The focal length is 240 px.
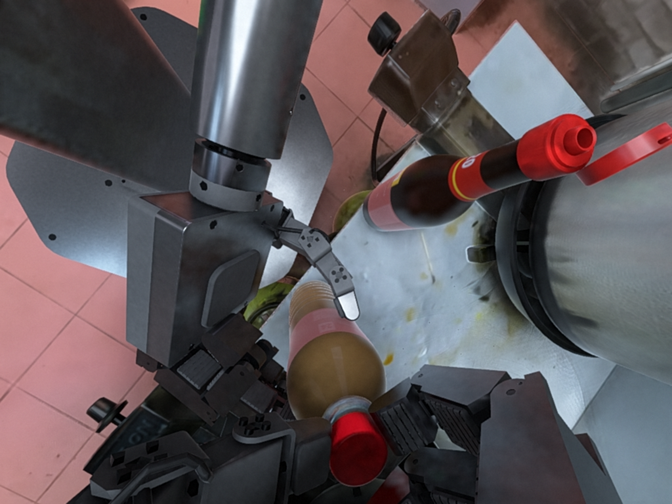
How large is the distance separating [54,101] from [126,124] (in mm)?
66

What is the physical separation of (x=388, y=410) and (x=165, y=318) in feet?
0.418

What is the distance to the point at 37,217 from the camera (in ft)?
1.476

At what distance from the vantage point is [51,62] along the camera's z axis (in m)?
0.161

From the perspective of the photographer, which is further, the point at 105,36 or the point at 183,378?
the point at 105,36

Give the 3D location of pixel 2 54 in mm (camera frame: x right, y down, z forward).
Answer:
(-192, -114, 139)

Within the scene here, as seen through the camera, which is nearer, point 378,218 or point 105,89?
point 105,89

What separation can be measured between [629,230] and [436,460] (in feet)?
0.845

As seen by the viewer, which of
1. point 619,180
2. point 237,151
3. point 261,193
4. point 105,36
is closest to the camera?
point 237,151

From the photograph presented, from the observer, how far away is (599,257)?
23.0 centimetres

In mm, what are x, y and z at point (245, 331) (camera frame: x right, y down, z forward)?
(-58, 50, 153)

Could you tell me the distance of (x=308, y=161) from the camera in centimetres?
52.5

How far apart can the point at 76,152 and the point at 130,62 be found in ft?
0.308

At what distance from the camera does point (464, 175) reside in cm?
17.7

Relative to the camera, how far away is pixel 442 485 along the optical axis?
0.318 ft

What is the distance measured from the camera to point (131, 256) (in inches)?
4.93

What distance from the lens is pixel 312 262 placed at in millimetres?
240
